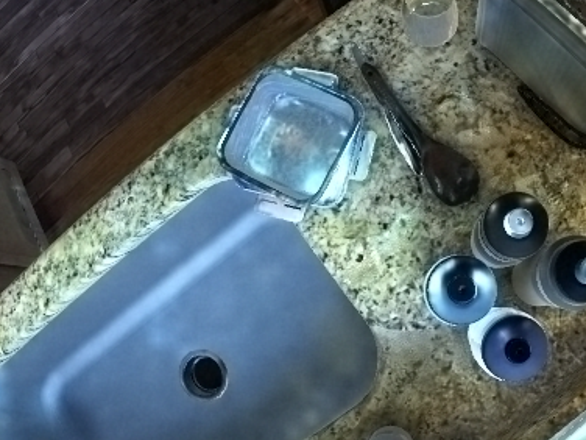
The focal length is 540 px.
In this image, which is closer: the cabinet door at pixel (7,236) or the kitchen utensil at pixel (458,172)?
a) the cabinet door
b) the kitchen utensil
b

Depth of the clear glass food container at pixel (267,130) from the viewer?
a) 15.3 inches
b) 30.6 inches
c) 7.7 inches
b

The point at (571,55) and the point at (167,300): which of them is farther from the lens?
a) the point at (571,55)
b) the point at (167,300)
b

Is the separation between the point at (5,418) and the camera under 20 inches?
a) No
b) Yes
a

